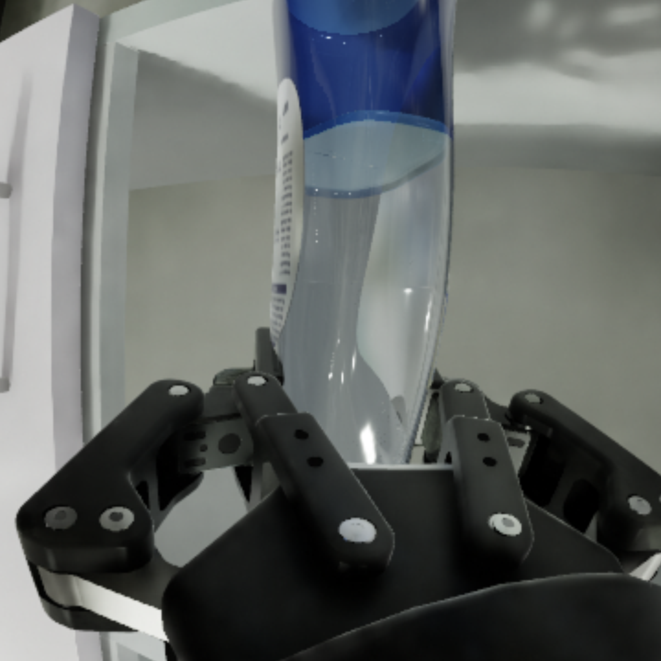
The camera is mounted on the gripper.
how far behind pixel 37,522, depth-wise, is the clear bottle at pixel 382,331? Use cm. A rough figure will do. Answer: 4 centimeters
Checking: how far is pixel 96,480 from my camera right now? Use cm. A rough figure will do. Answer: 8 centimeters
Relative to the camera, is pixel 239,456 nearer than pixel 2,103? Answer: Yes
